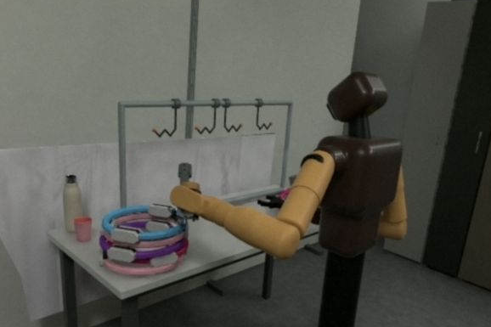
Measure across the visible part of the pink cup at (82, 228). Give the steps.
True span ≈ 9.8 cm
Endpoints: (82, 216), (82, 242)
Span in the image = 242 - 216 = 26 px
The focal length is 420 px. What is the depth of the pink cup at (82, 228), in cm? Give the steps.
Depth = focal length × true span / span in the image = 420 × 9.8 / 26 = 158.3 cm
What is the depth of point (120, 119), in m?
1.544
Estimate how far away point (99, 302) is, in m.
2.230
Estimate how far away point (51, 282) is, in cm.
179.1
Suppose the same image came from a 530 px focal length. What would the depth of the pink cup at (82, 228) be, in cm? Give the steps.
Depth = focal length × true span / span in the image = 530 × 9.8 / 26 = 199.8 cm
